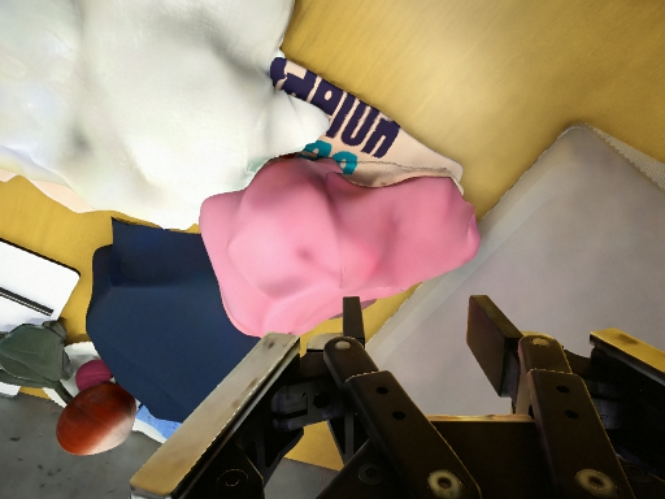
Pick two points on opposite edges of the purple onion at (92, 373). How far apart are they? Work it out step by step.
True size ≈ 3.1 cm
Opposite edges: (89, 361), (95, 385)
Size in pixels = √((95 - 89)² + (385 - 361)²) = 25 px
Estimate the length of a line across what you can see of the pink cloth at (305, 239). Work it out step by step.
True size ≈ 21.1 cm
Opposite edges: (216, 277), (453, 179)
Size in pixels = √((453 - 216)² + (277 - 179)²) = 256 px
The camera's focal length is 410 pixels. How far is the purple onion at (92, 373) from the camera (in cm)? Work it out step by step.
Distance = focal length · true size / size in pixels = 410 · 3.1 / 25 = 50.8 cm
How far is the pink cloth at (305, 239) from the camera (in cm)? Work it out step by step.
Distance = focal length · true size / size in pixels = 410 · 21.1 / 256 = 33.8 cm
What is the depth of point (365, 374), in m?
0.102
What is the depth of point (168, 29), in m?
0.262
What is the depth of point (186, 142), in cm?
29.1
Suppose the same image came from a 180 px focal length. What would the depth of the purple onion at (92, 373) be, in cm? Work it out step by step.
Distance = focal length · true size / size in pixels = 180 · 3.1 / 25 = 22.3 cm
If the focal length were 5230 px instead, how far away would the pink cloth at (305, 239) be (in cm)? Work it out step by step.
Distance = focal length · true size / size in pixels = 5230 · 21.1 / 256 = 431.1 cm
